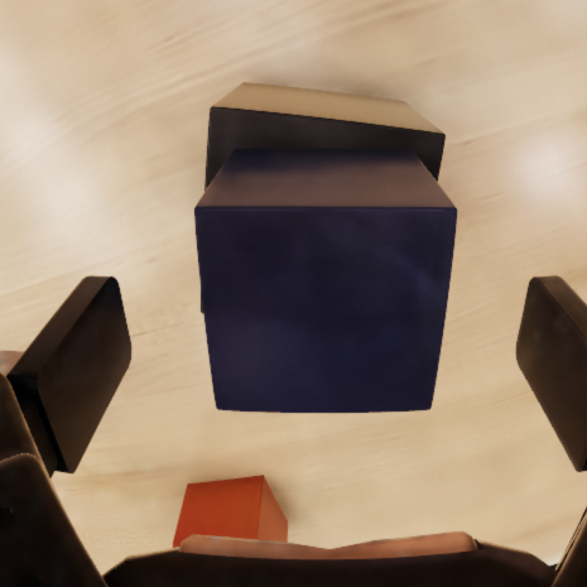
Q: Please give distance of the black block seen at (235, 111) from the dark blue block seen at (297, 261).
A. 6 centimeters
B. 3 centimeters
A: A. 6 centimeters
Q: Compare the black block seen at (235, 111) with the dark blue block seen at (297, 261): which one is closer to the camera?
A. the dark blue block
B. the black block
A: A. the dark blue block
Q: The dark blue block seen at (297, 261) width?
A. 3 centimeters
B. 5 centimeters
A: B. 5 centimeters
